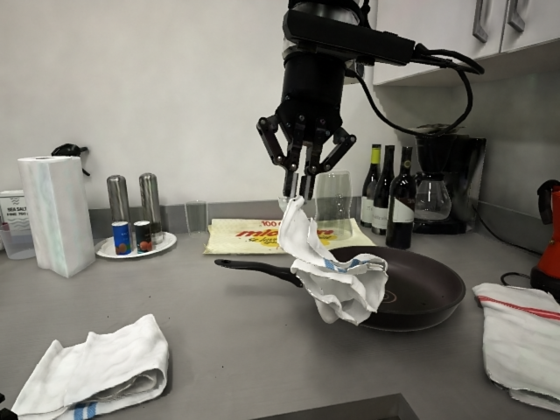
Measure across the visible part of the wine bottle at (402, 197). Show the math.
True size ≈ 7.1 cm
Edge pixels: (389, 196), (415, 198)
Size in pixels = √((415 - 389)² + (198 - 196)²) = 26 px
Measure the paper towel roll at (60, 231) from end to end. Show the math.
True size ≈ 29.7 cm
Edge pixels: (48, 156), (68, 277)
Size in pixels = √((68 - 48)² + (277 - 156)²) = 123 px
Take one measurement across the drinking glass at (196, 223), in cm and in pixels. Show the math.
True size ≈ 12.9 cm
Edge pixels: (196, 200), (196, 237)
Size in pixels = 237 - 200 = 37 px
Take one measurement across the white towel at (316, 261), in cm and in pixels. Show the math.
True size ≈ 15.1 cm
Edge pixels: (278, 232), (377, 308)
Size in pixels = √((377 - 278)² + (308 - 232)²) = 125 px
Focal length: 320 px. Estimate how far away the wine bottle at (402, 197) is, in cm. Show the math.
Distance from the camera = focal length × true size / size in pixels = 320 × 7.1 / 26 = 87.4 cm
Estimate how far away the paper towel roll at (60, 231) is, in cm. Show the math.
Distance from the camera = focal length × true size / size in pixels = 320 × 29.7 / 123 = 77.3 cm
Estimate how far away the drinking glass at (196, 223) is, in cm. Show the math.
Distance from the camera = focal length × true size / size in pixels = 320 × 12.9 / 37 = 111.6 cm
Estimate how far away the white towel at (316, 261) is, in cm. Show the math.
Distance from the camera = focal length × true size / size in pixels = 320 × 15.1 / 125 = 38.7 cm
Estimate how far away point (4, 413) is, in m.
0.23
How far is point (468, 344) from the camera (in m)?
0.55
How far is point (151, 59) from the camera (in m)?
0.99
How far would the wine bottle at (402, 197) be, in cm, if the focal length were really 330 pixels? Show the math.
Distance from the camera = focal length × true size / size in pixels = 330 × 7.1 / 26 = 90.1 cm
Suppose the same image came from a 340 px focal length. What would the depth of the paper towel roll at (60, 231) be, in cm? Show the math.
Distance from the camera = focal length × true size / size in pixels = 340 × 29.7 / 123 = 82.1 cm
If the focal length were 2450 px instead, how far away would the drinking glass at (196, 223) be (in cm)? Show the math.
Distance from the camera = focal length × true size / size in pixels = 2450 × 12.9 / 37 = 854.2 cm
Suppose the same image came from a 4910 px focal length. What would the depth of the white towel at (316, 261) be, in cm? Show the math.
Distance from the camera = focal length × true size / size in pixels = 4910 × 15.1 / 125 = 593.1 cm
